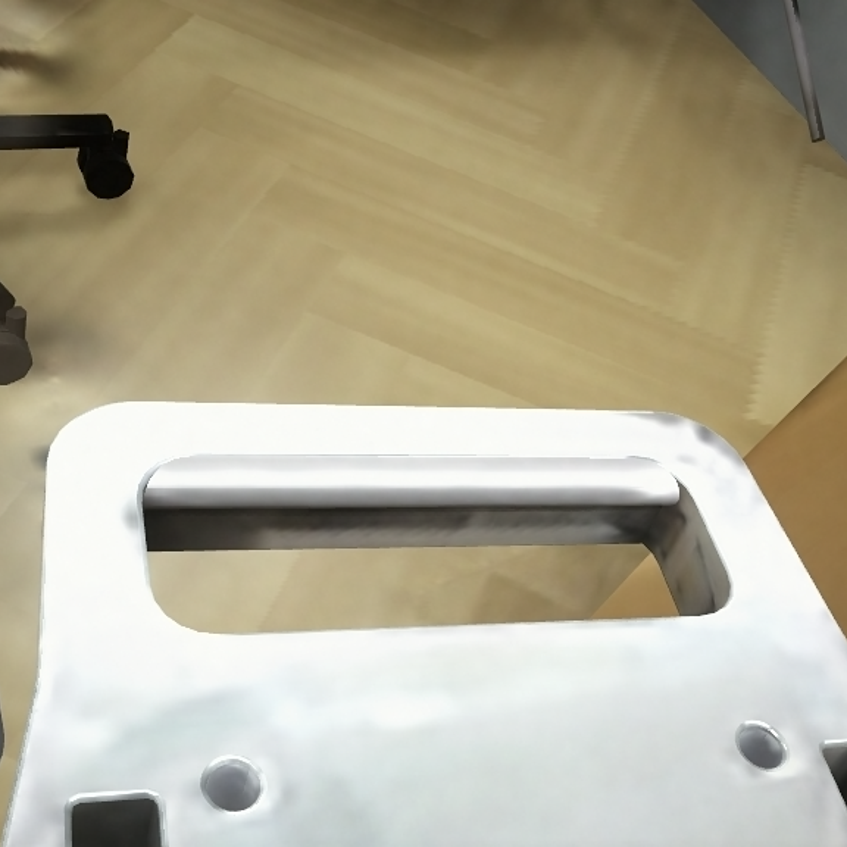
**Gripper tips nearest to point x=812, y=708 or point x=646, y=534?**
Point x=812, y=708.

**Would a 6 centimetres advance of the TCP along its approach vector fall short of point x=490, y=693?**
Yes.

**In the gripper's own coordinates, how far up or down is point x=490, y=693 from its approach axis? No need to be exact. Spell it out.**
Down by six centimetres.

